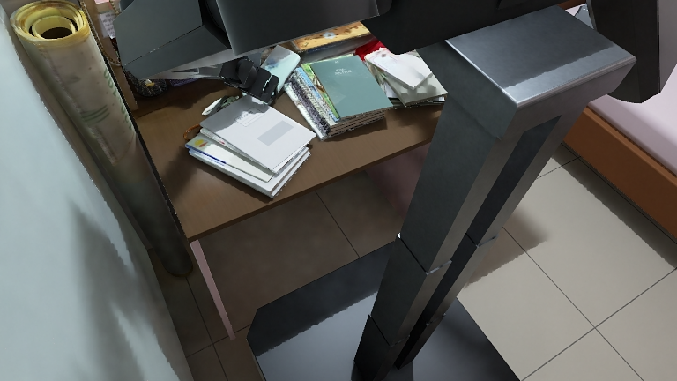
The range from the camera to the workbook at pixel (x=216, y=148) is 0.96 m.
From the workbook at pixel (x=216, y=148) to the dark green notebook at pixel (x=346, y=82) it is 0.36 m.
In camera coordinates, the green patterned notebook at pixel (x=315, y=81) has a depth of 1.08 m.
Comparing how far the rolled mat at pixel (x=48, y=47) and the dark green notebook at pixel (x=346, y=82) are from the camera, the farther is the dark green notebook.
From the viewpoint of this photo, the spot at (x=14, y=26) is 0.79 m away.
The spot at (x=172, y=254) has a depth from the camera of 1.43 m.
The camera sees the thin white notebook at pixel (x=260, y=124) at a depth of 1.00 m.
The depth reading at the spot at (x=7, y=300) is 0.35 m.
